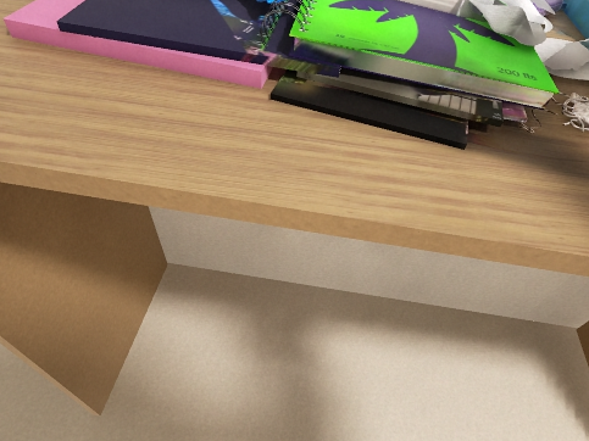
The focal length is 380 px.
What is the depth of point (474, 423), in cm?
88.4
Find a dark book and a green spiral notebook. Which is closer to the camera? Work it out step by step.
Dark book: pixel (383, 113), depth ≈ 28.0 cm
Green spiral notebook: pixel (387, 23), depth ≈ 30.8 cm
Compare the depths: 28.0 < 30.8
Closer: dark book
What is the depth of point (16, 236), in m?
0.50
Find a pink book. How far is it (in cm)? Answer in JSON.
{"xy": [50, 10], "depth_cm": 30.5}
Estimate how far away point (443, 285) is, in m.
0.99
